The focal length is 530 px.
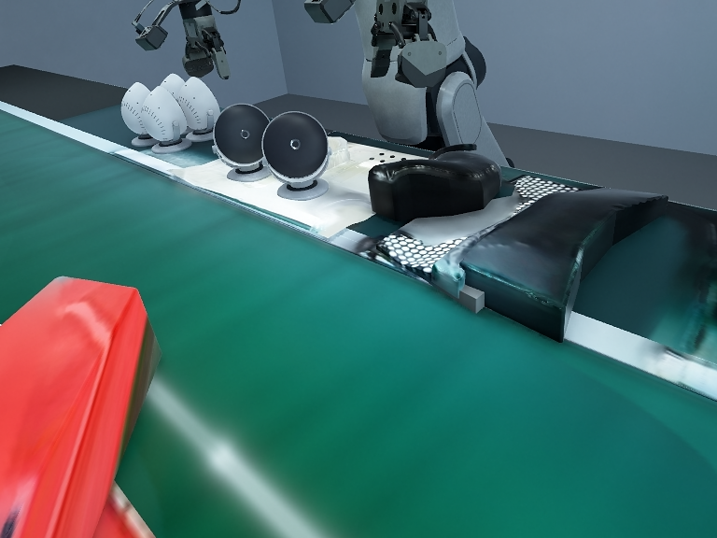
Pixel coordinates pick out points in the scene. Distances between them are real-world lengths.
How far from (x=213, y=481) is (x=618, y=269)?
522 mm

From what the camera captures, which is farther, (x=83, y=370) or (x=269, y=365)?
(x=269, y=365)

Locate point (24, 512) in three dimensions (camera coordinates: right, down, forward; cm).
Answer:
(-21.6, 15.7, 34.3)

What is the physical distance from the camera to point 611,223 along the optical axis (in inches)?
26.61

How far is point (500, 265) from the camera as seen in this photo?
23.80 inches

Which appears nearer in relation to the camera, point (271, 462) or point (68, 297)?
point (271, 462)

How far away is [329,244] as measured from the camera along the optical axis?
79.6 centimetres

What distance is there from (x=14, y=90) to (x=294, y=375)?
246.6 centimetres

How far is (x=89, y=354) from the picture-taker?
1.551ft

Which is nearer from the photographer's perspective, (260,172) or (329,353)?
(329,353)

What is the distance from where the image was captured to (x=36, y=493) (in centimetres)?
35.8

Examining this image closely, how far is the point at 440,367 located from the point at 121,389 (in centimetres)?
30.9

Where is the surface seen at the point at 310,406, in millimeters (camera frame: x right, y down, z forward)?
(-47, 134, 515)

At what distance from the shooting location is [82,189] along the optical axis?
3.697ft

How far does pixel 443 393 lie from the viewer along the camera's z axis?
51.1 centimetres

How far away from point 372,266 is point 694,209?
0.47 m

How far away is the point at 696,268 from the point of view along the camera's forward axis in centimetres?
64.0
